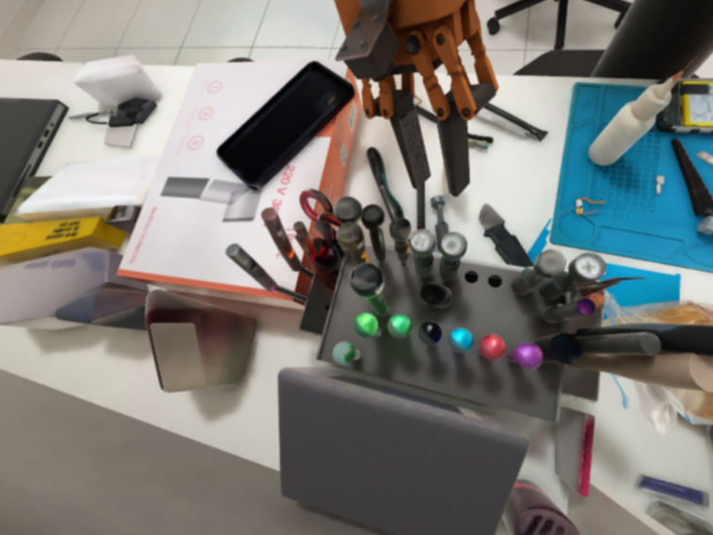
[INFO] point x=572, y=327 vs the dark grey box @ x=411, y=468 farther: point x=572, y=327
[INFO] true distance point x=572, y=327 to point x=199, y=246: 0.395 m
[INFO] depth of the black handled knife @ x=514, y=253: 0.342 m
[INFO] point x=512, y=483 depth from viewpoint: 0.187 m
